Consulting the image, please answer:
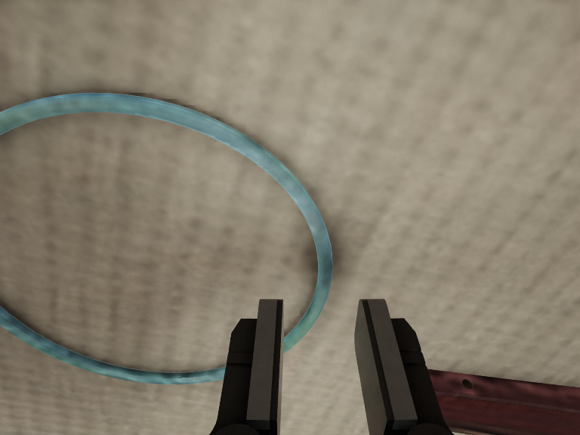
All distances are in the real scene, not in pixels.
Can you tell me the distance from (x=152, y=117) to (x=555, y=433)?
0.218 m

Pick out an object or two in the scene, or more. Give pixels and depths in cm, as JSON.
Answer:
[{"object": "blue ring", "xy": [93, 100], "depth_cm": 11.0}]

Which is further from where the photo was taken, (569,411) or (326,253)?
(569,411)

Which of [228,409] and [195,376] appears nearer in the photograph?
[228,409]

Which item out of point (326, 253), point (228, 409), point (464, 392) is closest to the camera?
point (228, 409)

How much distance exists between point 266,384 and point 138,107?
0.076m

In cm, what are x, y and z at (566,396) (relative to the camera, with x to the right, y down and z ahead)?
(12.3, 7.9, 19.1)

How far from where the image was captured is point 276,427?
0.307 feet

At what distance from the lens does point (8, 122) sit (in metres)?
0.113

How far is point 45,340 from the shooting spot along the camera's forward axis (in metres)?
0.172

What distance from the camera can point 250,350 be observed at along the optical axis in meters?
0.111

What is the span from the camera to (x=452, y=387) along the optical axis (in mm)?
182

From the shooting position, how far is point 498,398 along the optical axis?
182 millimetres

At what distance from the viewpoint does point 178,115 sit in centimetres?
11.2

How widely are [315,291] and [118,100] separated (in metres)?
0.089

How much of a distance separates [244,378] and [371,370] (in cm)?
3.2

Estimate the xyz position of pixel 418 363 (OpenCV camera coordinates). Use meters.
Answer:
(0.032, 0.037, 0.108)

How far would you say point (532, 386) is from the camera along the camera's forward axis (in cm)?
19.2
